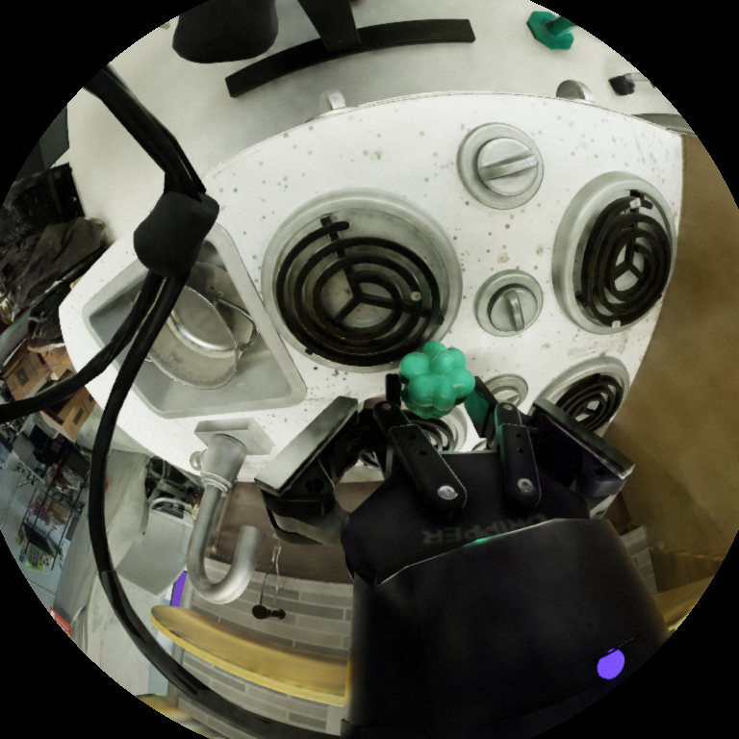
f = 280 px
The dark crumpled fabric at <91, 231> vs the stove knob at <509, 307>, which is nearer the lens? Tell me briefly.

Pretty sure it's the stove knob.

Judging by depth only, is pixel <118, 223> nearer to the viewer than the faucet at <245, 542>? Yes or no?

No.

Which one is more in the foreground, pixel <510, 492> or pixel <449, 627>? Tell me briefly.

Pixel <449, 627> is nearer.

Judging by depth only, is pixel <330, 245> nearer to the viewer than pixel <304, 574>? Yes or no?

Yes.

